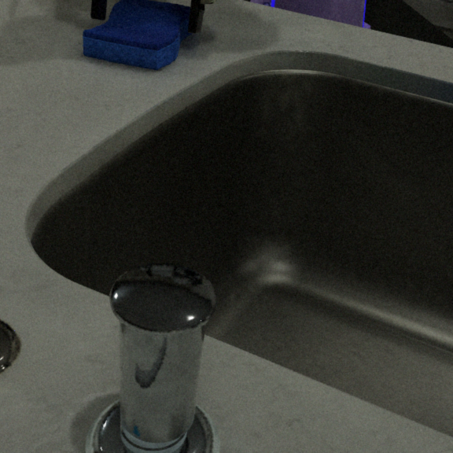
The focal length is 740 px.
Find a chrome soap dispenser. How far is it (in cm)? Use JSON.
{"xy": [149, 315], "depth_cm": 24.9}
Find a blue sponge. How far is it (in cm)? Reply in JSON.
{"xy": [132, 28], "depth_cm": 64.6}
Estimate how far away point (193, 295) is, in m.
0.259
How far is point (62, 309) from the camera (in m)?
0.370
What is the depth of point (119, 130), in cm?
53.9
